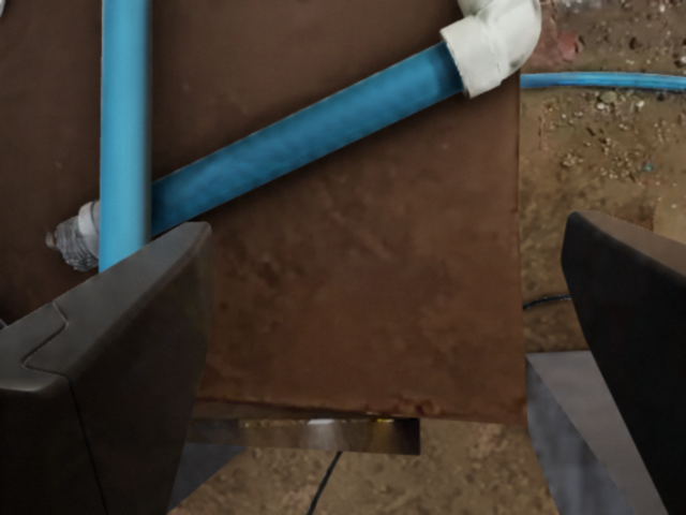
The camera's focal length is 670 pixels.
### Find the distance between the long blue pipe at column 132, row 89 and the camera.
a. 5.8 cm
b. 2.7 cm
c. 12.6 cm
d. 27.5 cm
d. 27.5 cm

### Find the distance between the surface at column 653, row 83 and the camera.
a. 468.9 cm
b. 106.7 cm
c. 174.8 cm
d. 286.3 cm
b. 106.7 cm

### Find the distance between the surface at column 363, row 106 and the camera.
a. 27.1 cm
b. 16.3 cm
a. 27.1 cm

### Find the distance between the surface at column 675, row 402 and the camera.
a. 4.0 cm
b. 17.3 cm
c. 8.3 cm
c. 8.3 cm

